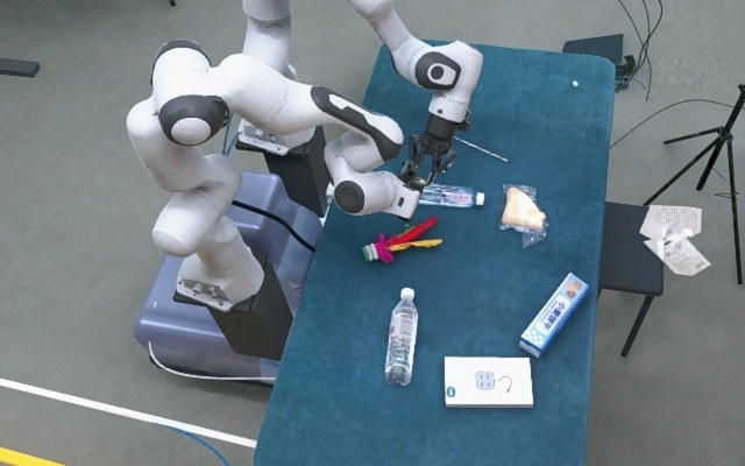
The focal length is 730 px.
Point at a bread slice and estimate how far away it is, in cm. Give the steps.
Position in the image: (525, 206)
Edges: (499, 213), (547, 219)
Size in the image = sqrt((547 - 499)^2 + (219 - 213)^2) = 48 px
Actual size ≈ 12.1 cm
Distance = focal length * actual size / size in the image = 730 * 12.1 / 48 = 184.0 cm
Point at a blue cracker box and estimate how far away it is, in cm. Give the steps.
Position in the image: (559, 311)
Edges: (527, 351), (580, 279)
Size in the image = sqrt((580 - 527)^2 + (351 - 279)^2) = 89 px
Actual size ≈ 21.8 cm
Distance = focal length * actual size / size in the image = 730 * 21.8 / 89 = 178.8 cm
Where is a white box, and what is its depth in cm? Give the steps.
Position in the image: (465, 378)
Edges: (444, 382), (530, 382)
Size in the image = 530 - 444 = 86 px
Actual size ≈ 19.2 cm
Distance = focal length * actual size / size in the image = 730 * 19.2 / 86 = 163.0 cm
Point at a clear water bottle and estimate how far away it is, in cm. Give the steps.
Position in the image: (396, 368)
Edges: (396, 385), (407, 294)
Size in the image = sqrt((407 - 396)^2 + (385 - 294)^2) = 92 px
Actual size ≈ 22.0 cm
Distance = focal length * actual size / size in the image = 730 * 22.0 / 92 = 174.6 cm
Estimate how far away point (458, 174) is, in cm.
200.4
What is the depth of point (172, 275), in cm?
232.9
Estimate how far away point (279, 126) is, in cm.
139.0
